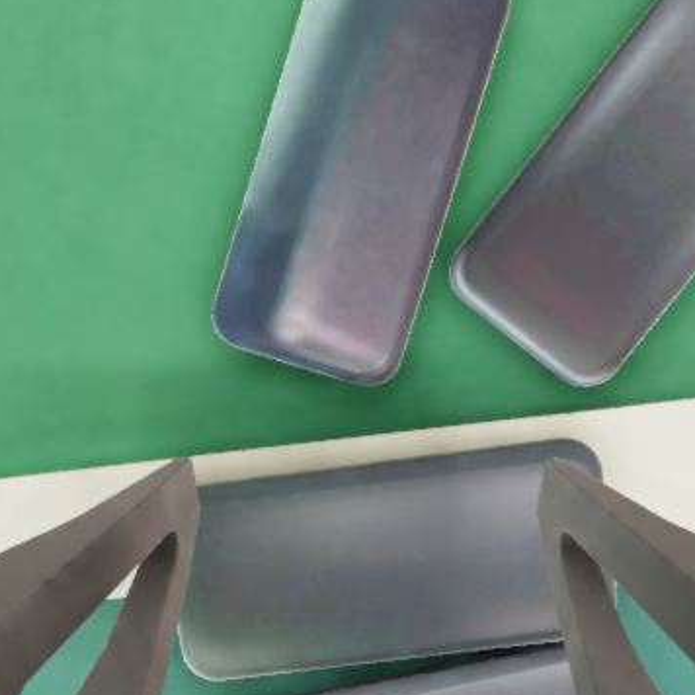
**Where is the dark rounded slab near 334,262 vertically relative to where my hand is pointing, in the wrist camera image?
A. up by 2.4 cm
B. down by 2.4 cm**
A.

**Where does pixel 391,483 sit relative to the end effector, in its frame, along all three axes?
A. right by 0.6 cm / down by 2.4 cm / forward by 2.8 cm
B. right by 0.6 cm / up by 2.4 cm / forward by 2.8 cm**
A.

**Horizontal alignment with pixel 432,430 requires moving which way, left or right?
A. left
B. right**
B.

**distance camera the dark rounded slab near 334,262
A. 16.4 cm
B. 7.5 cm**
A.

**how far forward along the approach axis is pixel 432,430 relative to the finger tips
A. 37.8 cm
B. 8.6 cm
C. 18.0 cm
D. 4.1 cm**
D.

